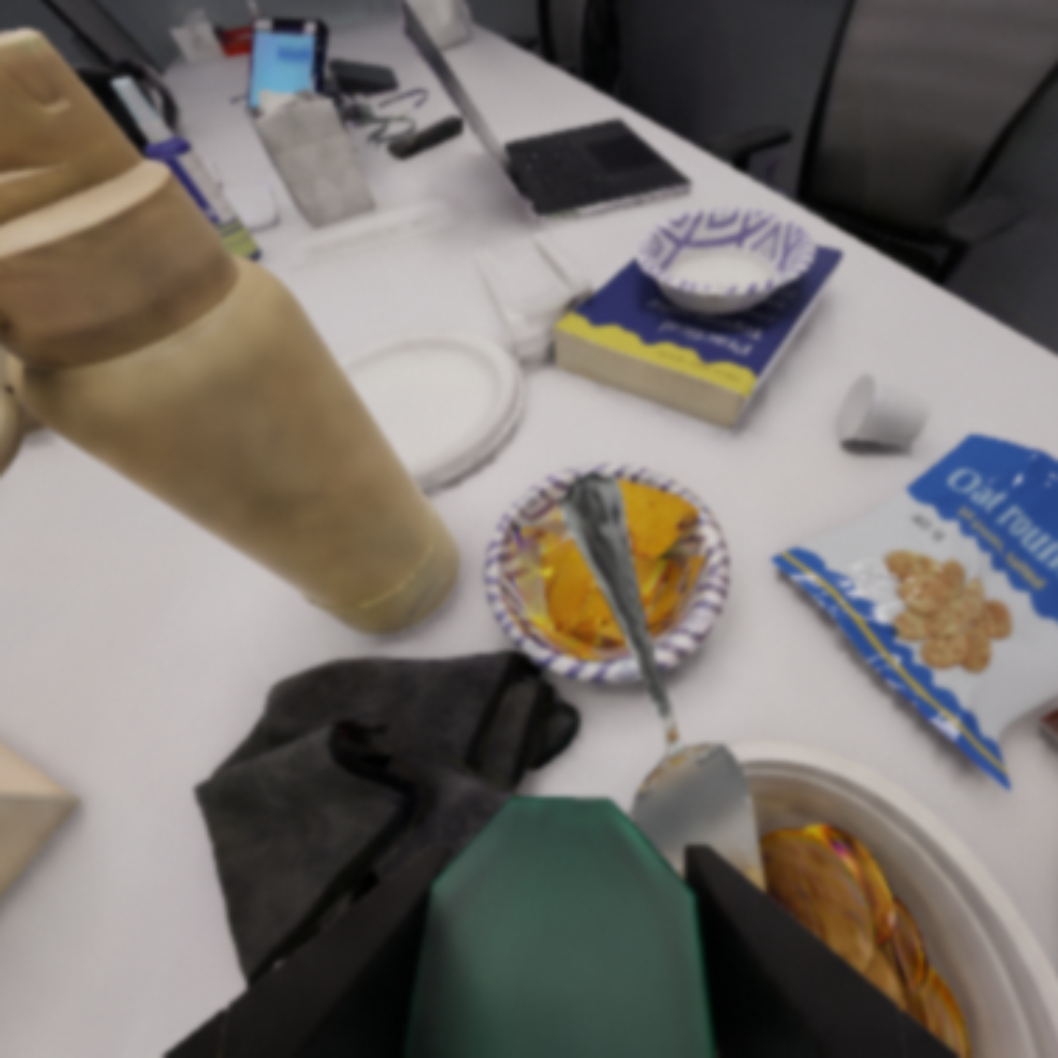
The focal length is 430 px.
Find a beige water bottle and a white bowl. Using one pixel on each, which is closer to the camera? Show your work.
Beige water bottle: pixel (343, 523), depth: about 19.7 cm
White bowl: pixel (1000, 949), depth: about 14.5 cm
Compare the depths: 14.5 < 19.7
Closer to the camera: white bowl
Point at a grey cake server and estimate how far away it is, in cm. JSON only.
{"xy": [688, 781], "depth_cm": 17.1}
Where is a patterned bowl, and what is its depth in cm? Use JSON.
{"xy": [517, 621], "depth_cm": 24.5}
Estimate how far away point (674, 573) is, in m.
0.282
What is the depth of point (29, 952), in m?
0.212
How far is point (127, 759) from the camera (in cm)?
25.9
